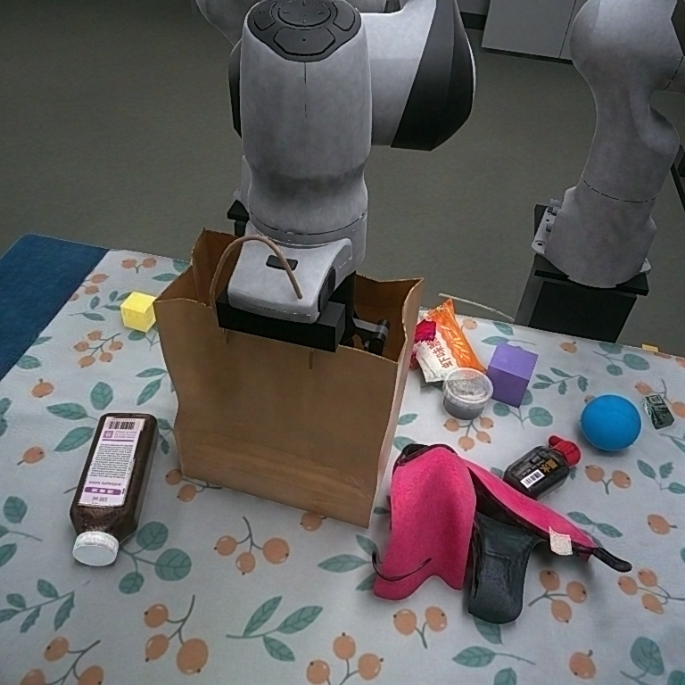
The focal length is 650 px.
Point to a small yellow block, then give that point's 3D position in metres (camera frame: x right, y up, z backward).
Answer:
[135,311], at (-0.265, 0.039, -0.838)

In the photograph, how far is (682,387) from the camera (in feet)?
2.798

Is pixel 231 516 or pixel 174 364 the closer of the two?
pixel 174 364

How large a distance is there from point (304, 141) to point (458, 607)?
448 mm

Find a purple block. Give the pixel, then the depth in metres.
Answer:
[521,363], 0.791 metres

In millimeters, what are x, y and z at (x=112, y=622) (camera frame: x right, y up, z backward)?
(-204, -248, -581)

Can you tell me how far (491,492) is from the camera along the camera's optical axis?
24.89 inches

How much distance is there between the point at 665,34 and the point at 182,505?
30.32 inches

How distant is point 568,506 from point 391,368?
0.334m

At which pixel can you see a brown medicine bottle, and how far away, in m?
(120, 437), 0.682 m

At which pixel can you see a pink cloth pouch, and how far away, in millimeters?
(433, 514), 604 millimeters

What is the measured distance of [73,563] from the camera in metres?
0.620

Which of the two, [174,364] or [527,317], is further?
[527,317]

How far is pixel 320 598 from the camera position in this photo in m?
0.611

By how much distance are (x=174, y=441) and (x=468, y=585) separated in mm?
349

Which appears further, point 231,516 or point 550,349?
point 550,349

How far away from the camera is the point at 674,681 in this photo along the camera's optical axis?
0.575 metres

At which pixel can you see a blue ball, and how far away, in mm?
[612,412], 728 mm

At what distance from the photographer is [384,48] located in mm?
464

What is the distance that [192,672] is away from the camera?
55.5cm

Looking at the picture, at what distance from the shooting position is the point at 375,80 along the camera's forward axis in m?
0.466

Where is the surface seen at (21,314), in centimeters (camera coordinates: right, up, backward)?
(-42.6, 3.7, -86.8)
